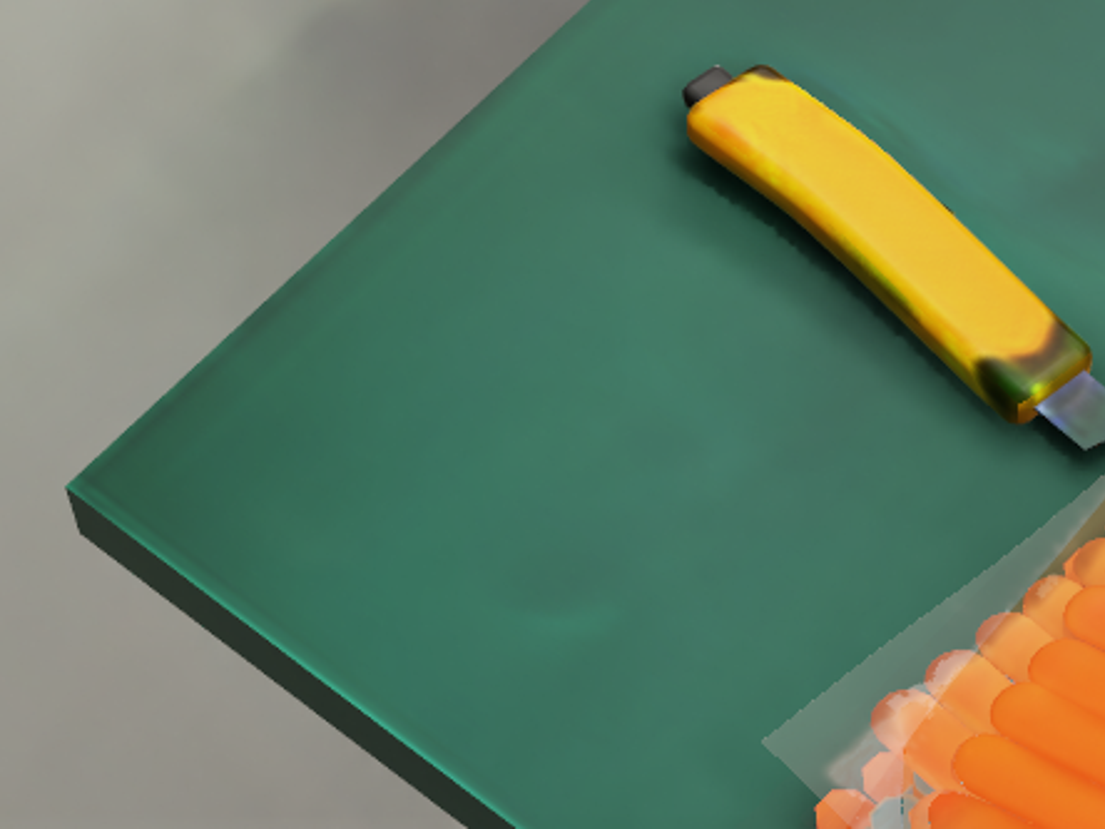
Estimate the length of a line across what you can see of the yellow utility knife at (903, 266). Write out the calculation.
True size ≈ 3.0 cm
Endpoints: (877, 296), (952, 212)
Apparent size = √((952 − 877)² + (296 − 212)²) = 113 px
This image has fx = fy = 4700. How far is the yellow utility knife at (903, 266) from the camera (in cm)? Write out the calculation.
Distance from the camera = focal length × true size ÷ apparent size = 4700 × 3.0 ÷ 113 = 124.8 cm
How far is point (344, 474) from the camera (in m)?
1.194
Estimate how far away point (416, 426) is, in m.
1.202
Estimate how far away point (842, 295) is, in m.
1.226
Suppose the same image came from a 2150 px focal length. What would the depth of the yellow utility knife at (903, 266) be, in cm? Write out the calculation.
Distance from the camera = focal length × true size ÷ apparent size = 2150 × 3.0 ÷ 113 = 57.1 cm
